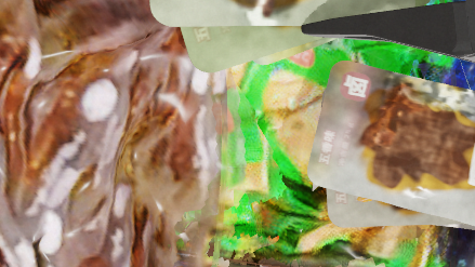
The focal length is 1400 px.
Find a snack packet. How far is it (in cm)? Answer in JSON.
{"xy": [419, 130], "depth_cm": 79.0}
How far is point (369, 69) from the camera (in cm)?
80.7
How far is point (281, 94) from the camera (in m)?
0.838
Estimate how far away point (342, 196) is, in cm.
78.8
